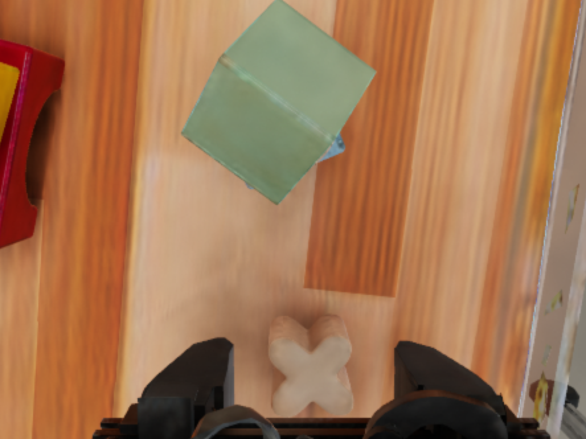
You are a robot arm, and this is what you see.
How far back from the lens is the red arch block @ [39, 78] (cm)? A rough figure will do.
About 20 centimeters
What's the distance to pixel [529, 279] from the camera position (cm)? A rough figure will do.
About 23 centimeters
Looking from the camera, how much further away is pixel [249, 197] than pixel [404, 427] (cm)? A rough figure will do.
About 9 centimeters
Checking: how far is the green wedge block @ [269, 83] from my camera right now (cm)? A rough figure will do.
About 14 centimeters
